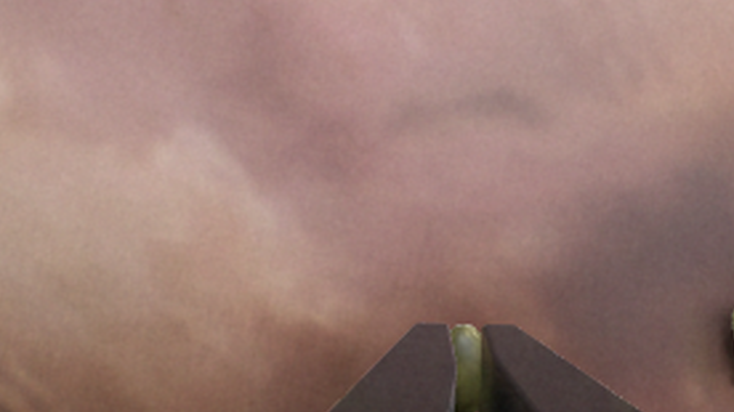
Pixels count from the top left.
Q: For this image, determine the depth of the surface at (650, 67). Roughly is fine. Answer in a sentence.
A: The depth is 0.13 metres.
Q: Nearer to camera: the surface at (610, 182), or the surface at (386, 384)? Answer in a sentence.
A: The surface at (386, 384) is in front.
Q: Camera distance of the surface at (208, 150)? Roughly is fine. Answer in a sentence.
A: The surface at (208, 150) sits about 0.13 metres away.
